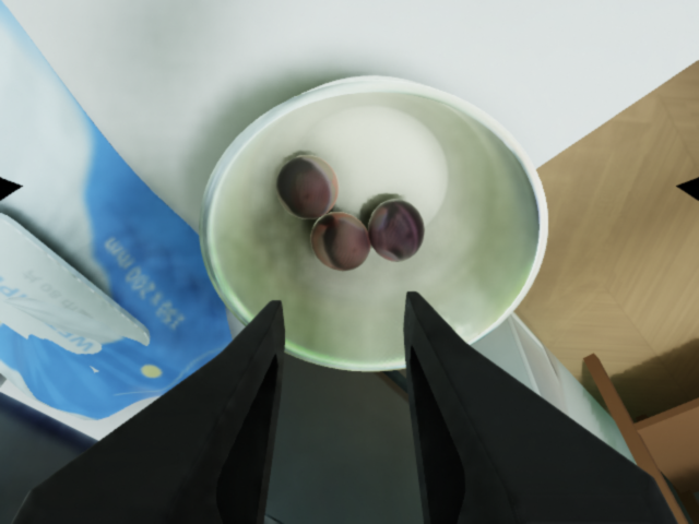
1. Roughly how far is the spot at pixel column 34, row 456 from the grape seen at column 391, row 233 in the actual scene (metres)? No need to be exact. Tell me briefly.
That's roughly 0.29 meters.
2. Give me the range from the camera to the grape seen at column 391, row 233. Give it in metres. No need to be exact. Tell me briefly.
Approximately 0.20 meters.
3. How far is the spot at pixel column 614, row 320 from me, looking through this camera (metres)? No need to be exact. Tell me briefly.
I'd say 1.33 meters.
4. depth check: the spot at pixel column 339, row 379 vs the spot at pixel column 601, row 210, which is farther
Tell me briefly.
Farther: the spot at pixel column 601, row 210
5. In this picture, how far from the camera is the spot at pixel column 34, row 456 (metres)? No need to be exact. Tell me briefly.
Approximately 0.31 meters.
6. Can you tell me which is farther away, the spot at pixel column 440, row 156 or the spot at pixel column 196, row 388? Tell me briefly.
That's the spot at pixel column 440, row 156.
